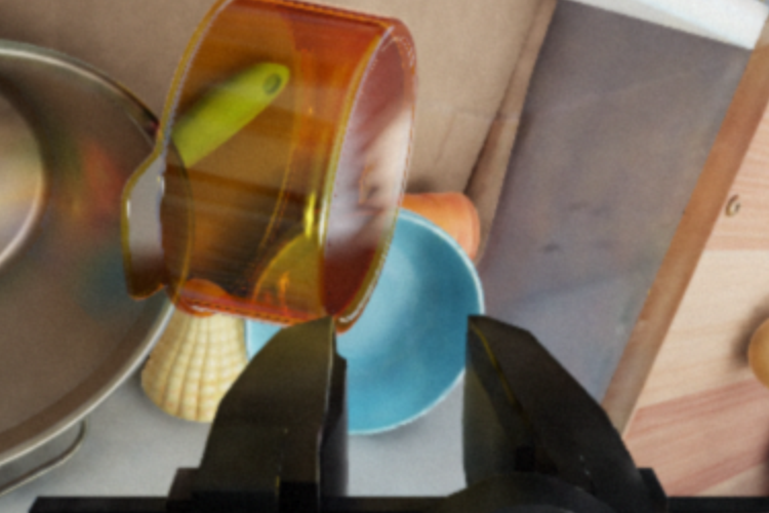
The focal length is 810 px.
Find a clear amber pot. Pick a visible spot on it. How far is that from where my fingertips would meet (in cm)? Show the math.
Where the fingertips would meet: pixel (404, 380), depth ≈ 14.1 cm
Clear amber pot: pixel (277, 195), depth ≈ 15.6 cm
Ahead = object depth − fingertip depth = 15.6 − 14.1 = 1.5 cm
Right of the fingertips ≈ -2.4 cm
Down from the fingertips ≈ -3.2 cm
Distance = √(ahead² + right² + down²) = √(1.5² + (-2.4)² + (-3.2)²) = 4.3 cm
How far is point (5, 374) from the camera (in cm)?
18.6
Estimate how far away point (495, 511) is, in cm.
8.5
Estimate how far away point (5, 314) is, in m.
0.194
